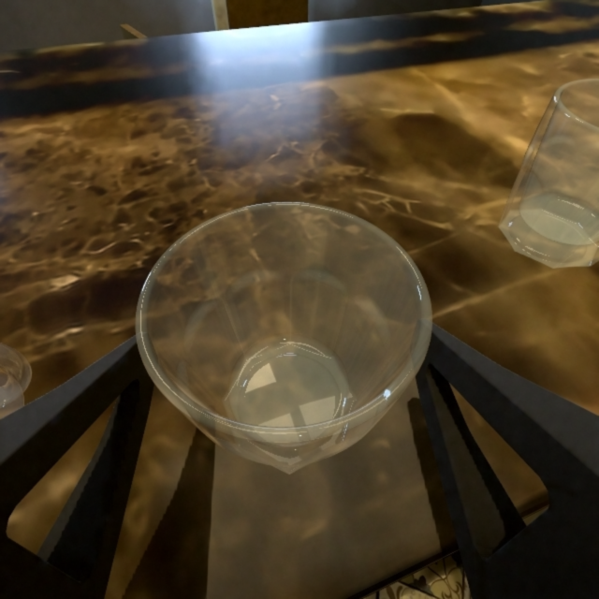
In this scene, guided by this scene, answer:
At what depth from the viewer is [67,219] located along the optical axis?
0.773 feet

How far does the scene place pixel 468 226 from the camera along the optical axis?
0.769 feet

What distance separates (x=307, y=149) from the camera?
296 mm

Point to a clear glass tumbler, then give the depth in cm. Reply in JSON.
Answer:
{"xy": [250, 317], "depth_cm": 14.6}

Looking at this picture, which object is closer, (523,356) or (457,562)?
(523,356)

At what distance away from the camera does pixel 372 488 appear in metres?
0.136

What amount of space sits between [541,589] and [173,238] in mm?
228

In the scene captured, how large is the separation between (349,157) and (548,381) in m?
0.218

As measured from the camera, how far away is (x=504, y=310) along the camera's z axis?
0.626ft

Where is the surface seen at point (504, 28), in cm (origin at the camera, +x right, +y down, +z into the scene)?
(31.8, -41.9, 52.1)

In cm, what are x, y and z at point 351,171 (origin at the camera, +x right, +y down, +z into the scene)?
(4.2, -10.4, 27.5)

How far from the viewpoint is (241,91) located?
0.370 metres

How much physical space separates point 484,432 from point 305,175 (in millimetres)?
215

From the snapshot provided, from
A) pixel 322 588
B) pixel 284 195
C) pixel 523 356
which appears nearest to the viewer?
pixel 322 588

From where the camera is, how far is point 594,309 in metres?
0.192

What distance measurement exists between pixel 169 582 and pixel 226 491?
3.2 cm

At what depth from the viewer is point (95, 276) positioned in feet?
0.668

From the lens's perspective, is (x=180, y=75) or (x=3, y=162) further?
(x=180, y=75)
